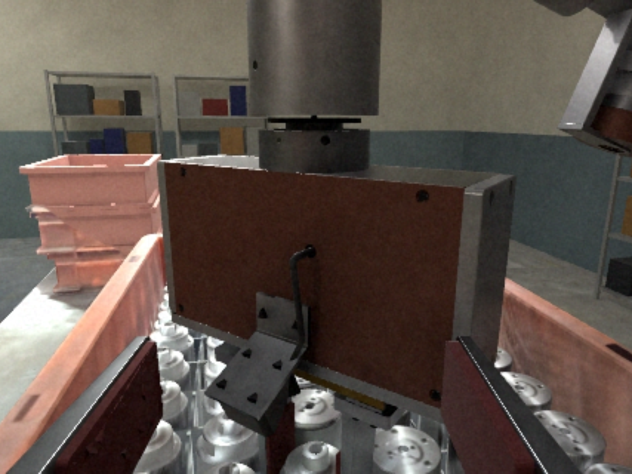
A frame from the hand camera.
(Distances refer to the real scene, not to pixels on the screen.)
Going straight from the spot at (631, 421) to the spot at (172, 254) covers 25.8 cm.
In the comparison between the spot at (65, 342) and the spot at (79, 459), the closer to the camera is the spot at (79, 459).
The spot at (172, 254) sits 22.6 cm from the camera.
The distance between the lens and the spot at (190, 313) is 22.7 cm.
Relative to the camera, the spot at (61, 360) sits at a depth of 25.6 cm.
The spot at (631, 421) appears at a camera distance of 24.9 cm.
